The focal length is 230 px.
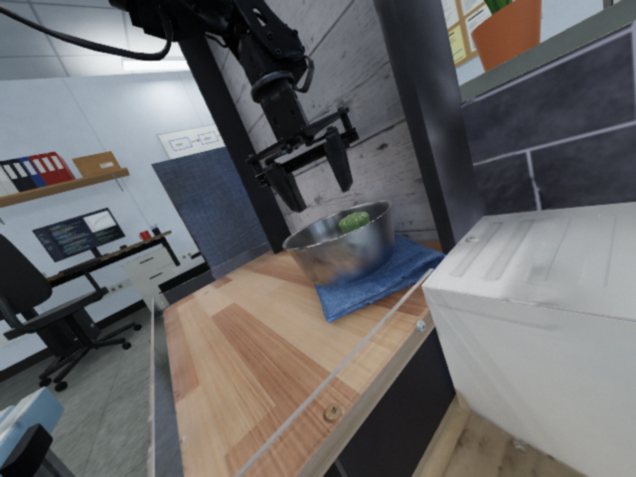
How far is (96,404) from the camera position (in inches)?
46.88

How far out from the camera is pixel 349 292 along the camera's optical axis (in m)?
0.19

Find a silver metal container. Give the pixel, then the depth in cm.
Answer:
[351,256], 18.7 cm

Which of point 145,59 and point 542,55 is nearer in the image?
point 145,59

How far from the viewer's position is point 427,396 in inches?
5.88

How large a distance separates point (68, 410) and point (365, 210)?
1.96 meters

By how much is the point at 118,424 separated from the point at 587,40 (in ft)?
6.12

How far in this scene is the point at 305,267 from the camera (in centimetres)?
20.9

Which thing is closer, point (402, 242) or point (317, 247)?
point (317, 247)

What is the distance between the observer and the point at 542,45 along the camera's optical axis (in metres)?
0.48

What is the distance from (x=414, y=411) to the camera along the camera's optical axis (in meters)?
0.14

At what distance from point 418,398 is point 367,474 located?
0.05 metres

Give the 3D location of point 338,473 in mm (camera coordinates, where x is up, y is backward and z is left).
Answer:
(-300, -295, -26)

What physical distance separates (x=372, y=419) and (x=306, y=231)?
0.631 feet

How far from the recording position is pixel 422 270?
186mm

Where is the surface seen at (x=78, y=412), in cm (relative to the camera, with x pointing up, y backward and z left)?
(-89.7, -118.9, 123.4)

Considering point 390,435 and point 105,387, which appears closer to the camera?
point 390,435

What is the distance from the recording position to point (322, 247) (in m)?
0.18
